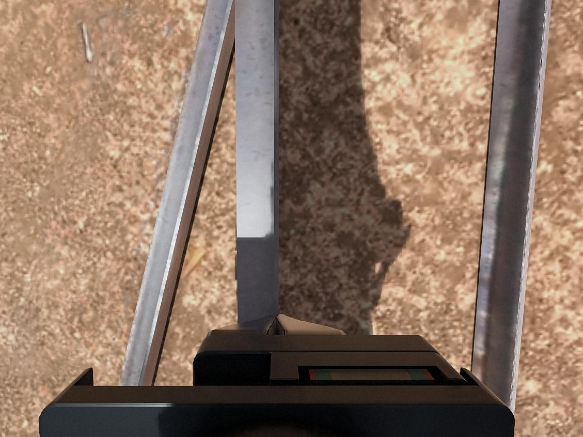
Where along the depth axis is the spot at pixel (576, 412), counting from the camera (centimetres)?
Answer:
24.0
In this picture, how far from the camera is the spot at pixel (48, 272) (centimetres)?
Answer:
21.3
dist the spot at pixel (367, 165) to the spot at pixel (345, 287) (centimetres)?
Answer:
9.1
Please estimate how far the spot at pixel (67, 82) lies from the spot at pixel (48, 272). (Unit: centimetres)
Answer:
14.0
Give me the depth of the spot at pixel (126, 327). (Unit: centimetres)
Answer:
22.0
